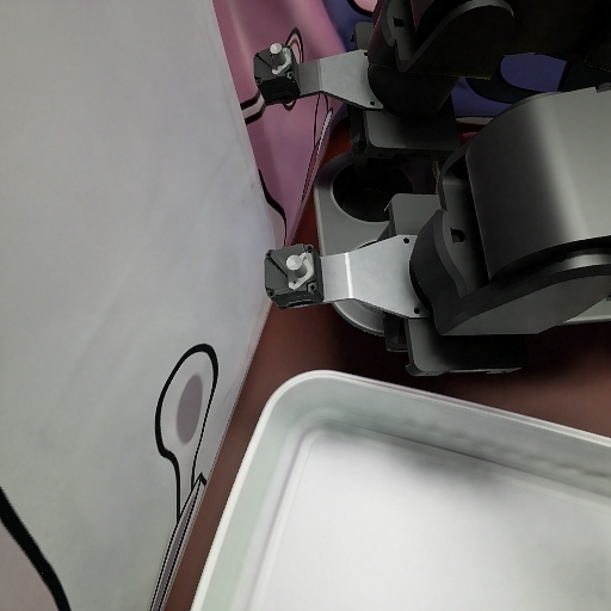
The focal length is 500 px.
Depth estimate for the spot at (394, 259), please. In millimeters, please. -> Its depth is about 267 mm.
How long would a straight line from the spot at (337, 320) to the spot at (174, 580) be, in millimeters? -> Best guess: 282 mm.
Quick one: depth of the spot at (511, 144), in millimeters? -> The camera is 185 mm from the spot at (511, 144).
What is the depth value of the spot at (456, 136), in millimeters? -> It's about 344 mm away.
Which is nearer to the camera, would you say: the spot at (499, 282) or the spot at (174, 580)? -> The spot at (499, 282) is closer to the camera.
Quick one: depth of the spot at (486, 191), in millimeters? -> Roughly 194 mm.
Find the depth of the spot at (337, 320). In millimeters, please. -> I'd say 533 mm.
